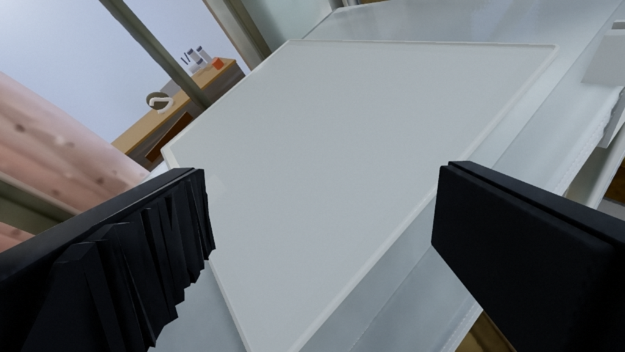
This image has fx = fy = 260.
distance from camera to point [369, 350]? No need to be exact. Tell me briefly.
13cm from the camera.
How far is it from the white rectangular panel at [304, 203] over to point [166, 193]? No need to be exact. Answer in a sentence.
I'd say 15cm.
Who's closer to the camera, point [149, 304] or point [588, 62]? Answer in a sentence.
Pretty sure it's point [149, 304].
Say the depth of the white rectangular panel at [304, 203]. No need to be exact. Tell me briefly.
About 21cm.
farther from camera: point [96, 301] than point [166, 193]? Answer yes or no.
no
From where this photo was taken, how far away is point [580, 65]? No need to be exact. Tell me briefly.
18cm.
